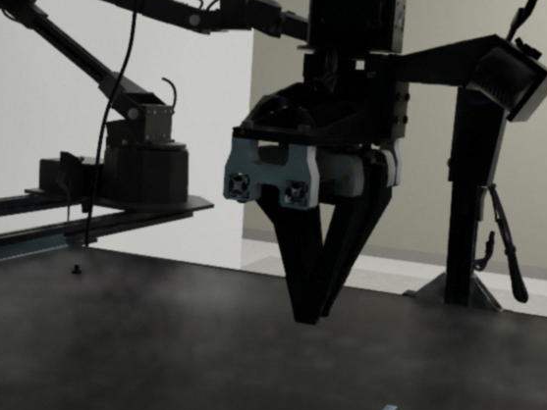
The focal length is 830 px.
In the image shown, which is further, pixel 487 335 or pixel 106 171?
pixel 106 171

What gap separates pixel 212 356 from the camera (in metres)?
0.55

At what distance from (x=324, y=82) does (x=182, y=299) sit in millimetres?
329

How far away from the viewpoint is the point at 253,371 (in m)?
0.52

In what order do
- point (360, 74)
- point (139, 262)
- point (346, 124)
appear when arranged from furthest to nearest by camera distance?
point (139, 262), point (360, 74), point (346, 124)

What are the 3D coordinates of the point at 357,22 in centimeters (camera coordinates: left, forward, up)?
(-4.2, 41.4, 9.2)

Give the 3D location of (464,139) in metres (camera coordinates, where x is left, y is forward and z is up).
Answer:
(-0.161, 0.696, 0.055)

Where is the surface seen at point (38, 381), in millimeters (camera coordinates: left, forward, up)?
(134, 484, -100)

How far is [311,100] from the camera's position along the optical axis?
438mm

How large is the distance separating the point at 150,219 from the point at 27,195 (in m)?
0.18

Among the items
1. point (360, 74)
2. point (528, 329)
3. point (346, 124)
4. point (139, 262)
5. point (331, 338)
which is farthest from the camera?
point (139, 262)

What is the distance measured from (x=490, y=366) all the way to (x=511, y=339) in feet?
0.24

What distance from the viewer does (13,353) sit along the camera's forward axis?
1.736 ft

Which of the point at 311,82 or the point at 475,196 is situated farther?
the point at 475,196

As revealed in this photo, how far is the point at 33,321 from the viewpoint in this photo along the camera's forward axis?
603 mm

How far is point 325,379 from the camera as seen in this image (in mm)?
513

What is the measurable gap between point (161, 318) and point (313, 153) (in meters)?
0.28

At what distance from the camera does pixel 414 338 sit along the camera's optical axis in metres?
0.61

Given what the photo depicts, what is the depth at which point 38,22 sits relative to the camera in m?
1.10

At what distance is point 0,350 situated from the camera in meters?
0.53

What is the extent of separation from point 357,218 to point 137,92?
0.70m

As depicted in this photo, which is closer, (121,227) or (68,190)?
(121,227)

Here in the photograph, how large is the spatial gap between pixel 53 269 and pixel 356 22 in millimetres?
455
